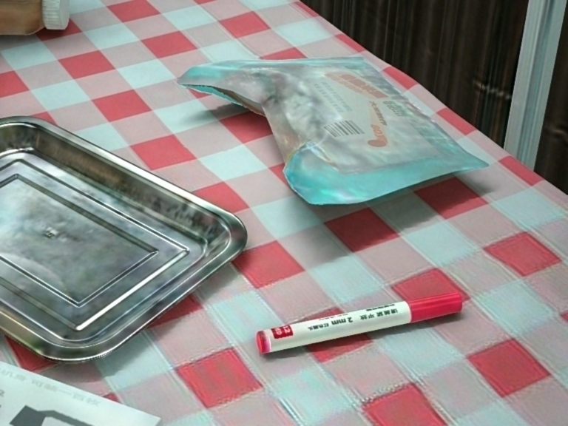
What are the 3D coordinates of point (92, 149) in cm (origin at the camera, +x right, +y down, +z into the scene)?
(-14.7, -4.9, 82.9)

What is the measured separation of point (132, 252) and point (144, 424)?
0.707 feet

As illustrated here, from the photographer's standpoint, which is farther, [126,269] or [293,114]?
[293,114]

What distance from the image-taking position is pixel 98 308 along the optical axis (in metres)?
0.705

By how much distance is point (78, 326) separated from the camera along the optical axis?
2.268 feet

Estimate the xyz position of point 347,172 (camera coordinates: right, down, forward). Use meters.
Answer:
(0.045, -0.029, 0.774)

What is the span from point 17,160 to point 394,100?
0.301 m

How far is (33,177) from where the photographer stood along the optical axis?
0.822 m

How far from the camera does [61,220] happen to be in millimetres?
781

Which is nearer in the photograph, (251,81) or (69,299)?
(69,299)

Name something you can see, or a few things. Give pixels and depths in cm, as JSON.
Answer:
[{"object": "silver metal tray", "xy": [121, 248], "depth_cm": 75.7}]

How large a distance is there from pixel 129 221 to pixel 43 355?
0.154 m

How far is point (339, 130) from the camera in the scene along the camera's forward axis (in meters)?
0.802

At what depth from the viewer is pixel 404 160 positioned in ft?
2.618

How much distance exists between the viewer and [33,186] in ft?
2.671

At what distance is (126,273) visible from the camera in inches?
28.94

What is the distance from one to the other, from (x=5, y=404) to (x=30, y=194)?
0.269m

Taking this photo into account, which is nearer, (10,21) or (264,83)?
(264,83)
